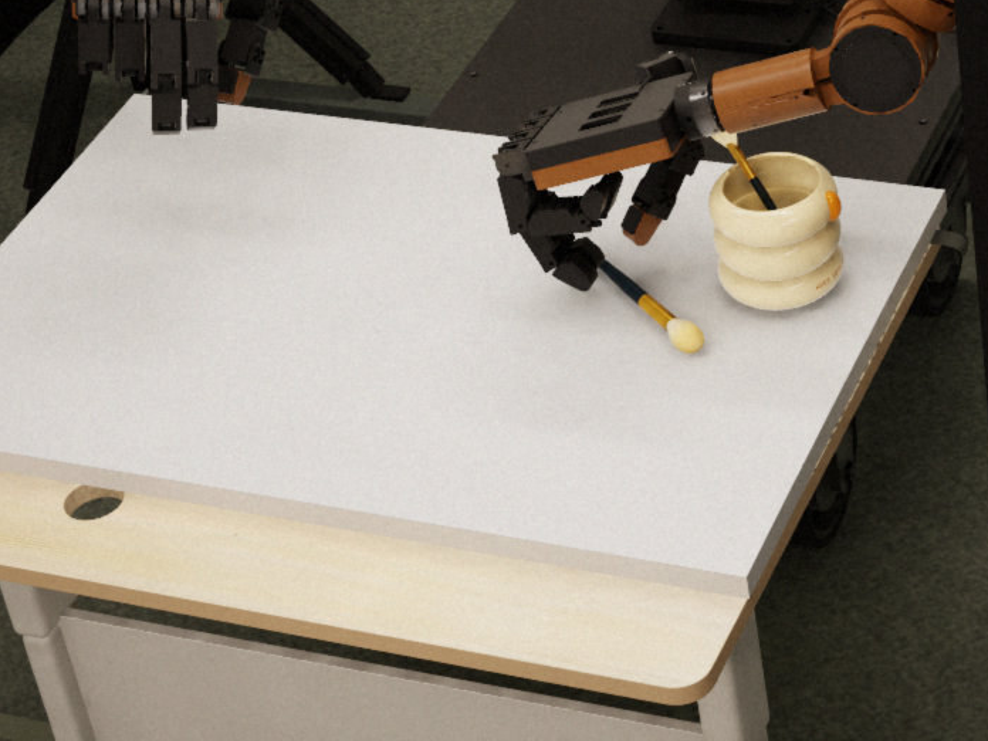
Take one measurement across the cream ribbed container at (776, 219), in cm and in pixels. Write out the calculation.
Physical size ≈ 13.5 cm
Endpoints: (767, 153), (790, 309)
Size in pixels = sqrt((790 - 767)^2 + (309 - 153)^2) = 158 px
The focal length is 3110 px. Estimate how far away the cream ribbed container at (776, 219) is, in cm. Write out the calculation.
Depth = focal length * physical size / size in pixels = 3110 * 13.5 / 158 = 265.7 cm
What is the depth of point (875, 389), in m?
3.47
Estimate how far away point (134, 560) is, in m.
2.42
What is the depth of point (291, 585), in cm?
237.5
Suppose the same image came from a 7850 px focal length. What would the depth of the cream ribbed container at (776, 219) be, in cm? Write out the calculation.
Depth = focal length * physical size / size in pixels = 7850 * 13.5 / 158 = 670.7 cm
